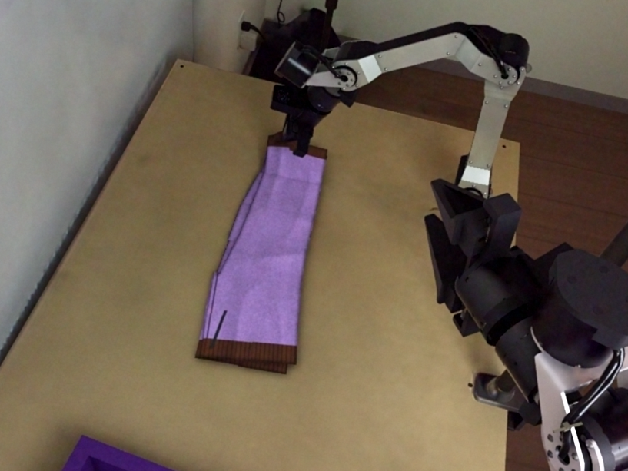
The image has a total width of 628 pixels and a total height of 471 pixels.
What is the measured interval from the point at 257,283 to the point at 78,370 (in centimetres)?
31.8

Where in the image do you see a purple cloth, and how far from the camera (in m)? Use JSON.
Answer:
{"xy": [257, 252], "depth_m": 1.190}

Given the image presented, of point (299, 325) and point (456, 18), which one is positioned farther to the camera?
point (456, 18)

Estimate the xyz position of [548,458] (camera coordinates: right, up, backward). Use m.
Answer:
(0.168, -0.160, -0.487)

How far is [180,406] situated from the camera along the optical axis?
1.006 m

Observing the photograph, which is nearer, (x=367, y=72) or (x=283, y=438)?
(x=283, y=438)

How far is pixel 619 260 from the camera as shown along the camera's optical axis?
0.784m

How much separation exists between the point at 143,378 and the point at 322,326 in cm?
30.0

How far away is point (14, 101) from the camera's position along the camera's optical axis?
0.913m

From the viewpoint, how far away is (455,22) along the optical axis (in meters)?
1.026

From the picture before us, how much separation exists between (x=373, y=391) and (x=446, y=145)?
604 millimetres

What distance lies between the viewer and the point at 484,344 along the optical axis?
114.5 cm

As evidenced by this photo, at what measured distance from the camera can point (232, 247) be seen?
3.904 ft

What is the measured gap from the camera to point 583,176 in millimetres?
2582

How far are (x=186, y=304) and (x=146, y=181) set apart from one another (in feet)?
0.933

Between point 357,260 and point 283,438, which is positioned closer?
point 283,438

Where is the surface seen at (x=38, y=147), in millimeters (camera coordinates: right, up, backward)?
(-418, 133, -1015)

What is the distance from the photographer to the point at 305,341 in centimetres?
110.3
